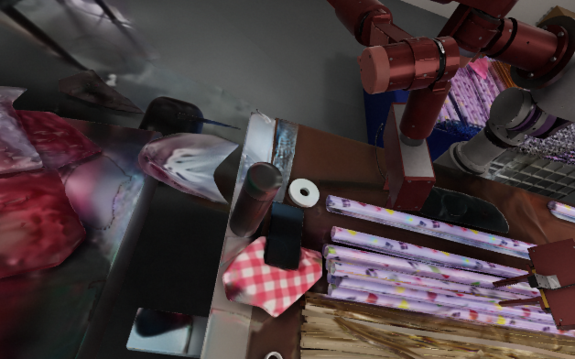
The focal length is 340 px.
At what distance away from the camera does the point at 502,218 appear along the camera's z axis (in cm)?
98.1

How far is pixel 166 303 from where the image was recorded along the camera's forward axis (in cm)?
133.5

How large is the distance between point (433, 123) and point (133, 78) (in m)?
1.864

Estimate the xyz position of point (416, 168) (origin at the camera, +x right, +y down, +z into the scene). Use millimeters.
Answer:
(185, -16, 488)

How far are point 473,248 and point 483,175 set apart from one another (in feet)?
1.290

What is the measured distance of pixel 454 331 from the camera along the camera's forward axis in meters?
0.778

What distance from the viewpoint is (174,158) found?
92.1cm

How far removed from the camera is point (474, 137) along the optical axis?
1.175 m

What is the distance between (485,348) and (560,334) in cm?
24.7

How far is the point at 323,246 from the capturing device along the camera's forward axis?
788 mm

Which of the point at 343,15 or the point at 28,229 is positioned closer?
the point at 343,15

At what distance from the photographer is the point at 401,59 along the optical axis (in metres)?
0.380

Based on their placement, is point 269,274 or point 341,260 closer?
point 269,274

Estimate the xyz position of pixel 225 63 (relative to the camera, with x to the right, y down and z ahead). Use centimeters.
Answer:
(-40.5, -76.0, 222.0)

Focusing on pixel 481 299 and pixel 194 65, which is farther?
pixel 194 65

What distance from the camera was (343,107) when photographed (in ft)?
7.687

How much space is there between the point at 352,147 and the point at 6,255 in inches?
36.03
